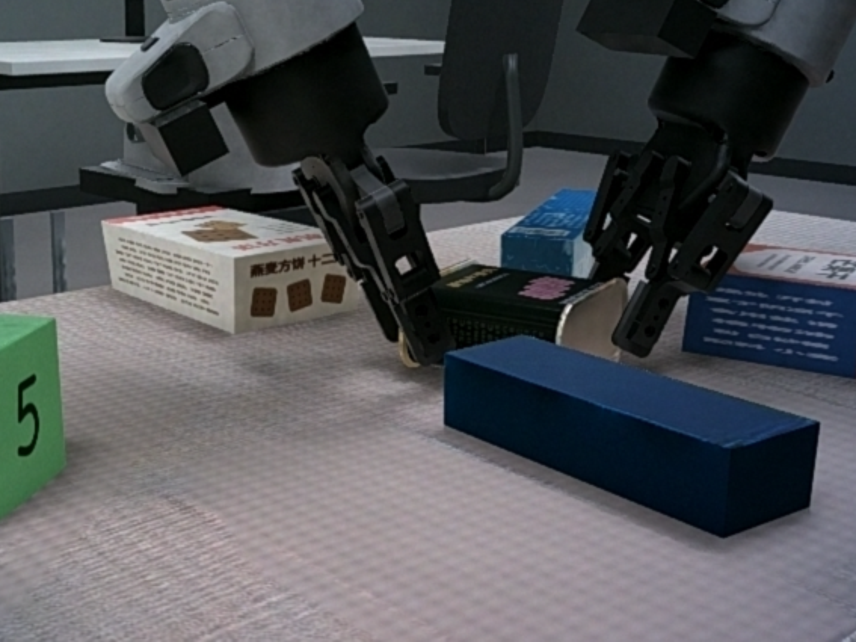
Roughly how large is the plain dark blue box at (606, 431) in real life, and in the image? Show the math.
Physical size ≈ 16.8 cm
Opposite edges: (444, 384), (812, 492)
Size in pixels = √((812 - 444)² + (492 - 384)²) = 384 px
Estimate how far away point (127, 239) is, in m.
0.859
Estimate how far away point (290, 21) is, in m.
0.609
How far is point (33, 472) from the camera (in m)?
0.540
